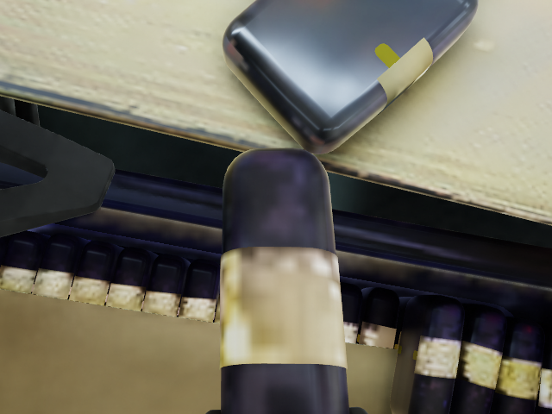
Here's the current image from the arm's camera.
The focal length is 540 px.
The photo places the point at (x=123, y=218) at a depth of 29.1 centimeters.
Seen from the camera, the point at (x=107, y=144) lies at a depth of 96.2 centimeters.
The point at (x=249, y=105) lies at roughly 20.9 centimeters from the camera.
From the camera, the point at (x=2, y=327) is more distant than the point at (x=530, y=170) by 16.9 centimeters.
In this image, the depth of the point at (x=70, y=197) is roughly 12.5 centimeters.
Measured from the camera, the point at (x=433, y=164) is 20.8 centimeters away.
